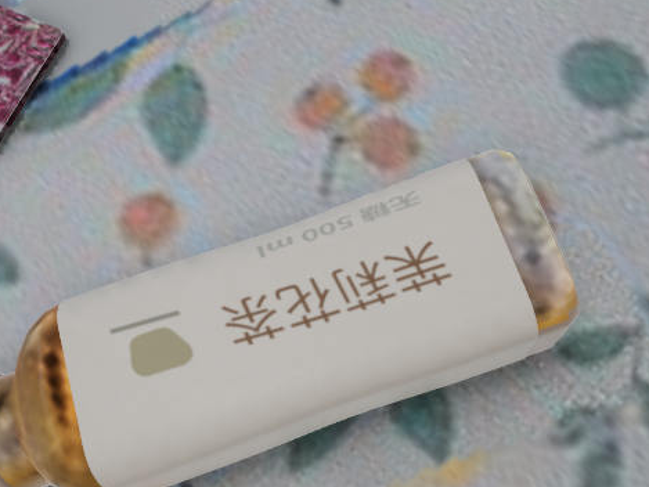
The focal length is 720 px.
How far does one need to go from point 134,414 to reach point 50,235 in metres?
0.107

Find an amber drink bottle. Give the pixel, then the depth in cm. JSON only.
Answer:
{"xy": [125, 394], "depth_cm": 19.5}

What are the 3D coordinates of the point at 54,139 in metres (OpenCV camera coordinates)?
(-0.104, -0.040, 0.288)

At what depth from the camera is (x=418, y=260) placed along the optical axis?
0.640 ft

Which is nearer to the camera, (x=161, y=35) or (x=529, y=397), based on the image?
(x=529, y=397)

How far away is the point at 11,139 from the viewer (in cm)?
29.0

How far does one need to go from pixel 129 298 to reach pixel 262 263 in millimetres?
38

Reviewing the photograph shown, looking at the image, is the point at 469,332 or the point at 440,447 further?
the point at 440,447

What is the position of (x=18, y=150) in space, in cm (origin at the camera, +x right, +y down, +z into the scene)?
(-11.8, -3.6, 28.8)

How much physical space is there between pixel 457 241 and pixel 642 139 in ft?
0.339

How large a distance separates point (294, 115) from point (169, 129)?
4.8 centimetres

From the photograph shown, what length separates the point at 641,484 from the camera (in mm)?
217

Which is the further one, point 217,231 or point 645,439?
point 217,231

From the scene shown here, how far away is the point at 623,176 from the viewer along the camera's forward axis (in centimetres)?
24.9

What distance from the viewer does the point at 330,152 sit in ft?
0.880

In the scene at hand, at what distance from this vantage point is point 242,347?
0.640ft

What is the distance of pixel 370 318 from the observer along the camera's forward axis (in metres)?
0.192

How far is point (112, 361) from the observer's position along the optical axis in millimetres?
199
